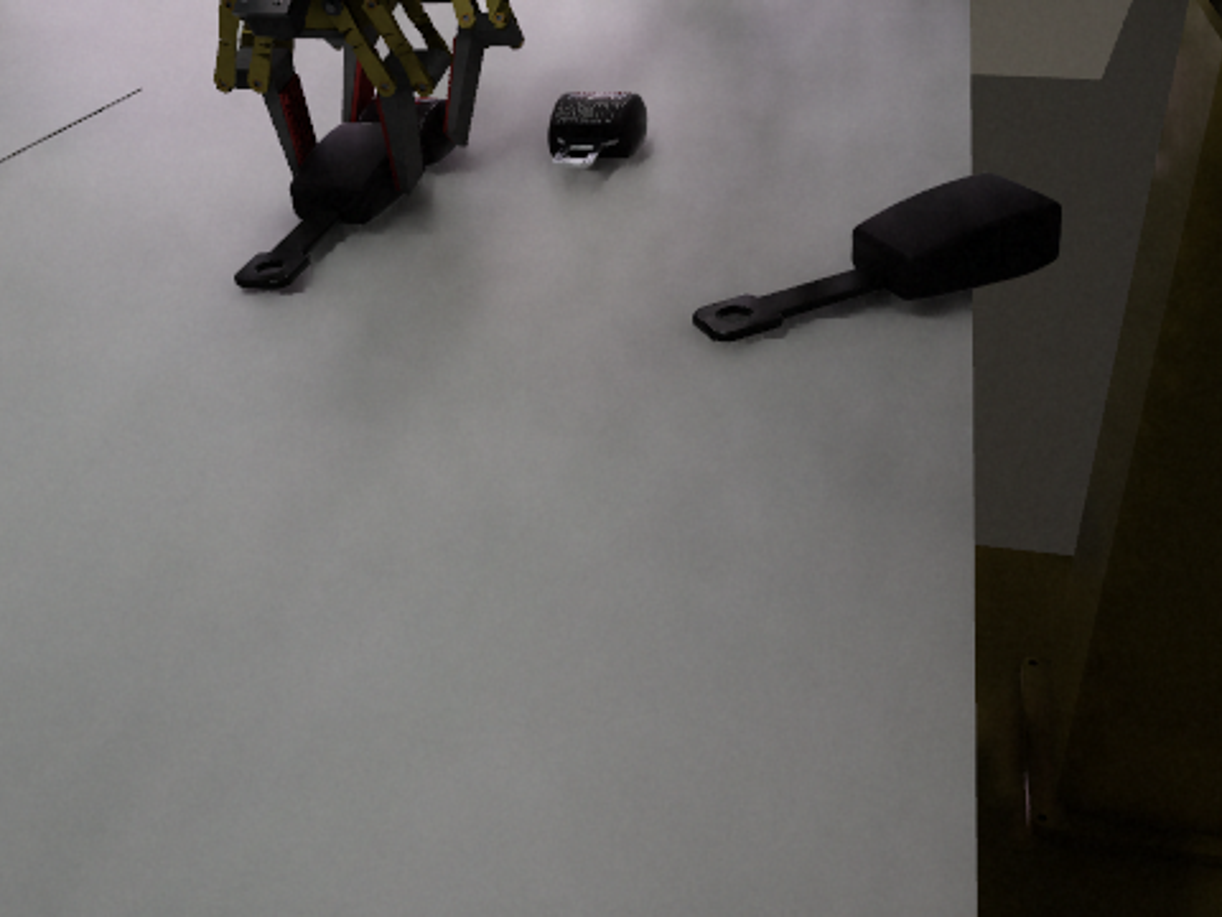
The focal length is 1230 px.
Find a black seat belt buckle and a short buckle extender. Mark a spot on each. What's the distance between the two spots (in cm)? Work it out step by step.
Black seat belt buckle: at (344, 156), depth ≈ 64.3 cm
Short buckle extender: at (622, 128), depth ≈ 68.4 cm
Difference in the image plane ≈ 15.0 cm
Depth difference = 68.4 − 64.3 = 4.1 cm
Distance = √(difference in the image plane² + depth difference²) = √(15.0² + 4.1²) = 15.6 cm
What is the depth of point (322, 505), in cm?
41.8
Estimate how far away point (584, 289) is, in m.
0.554
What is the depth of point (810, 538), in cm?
38.3
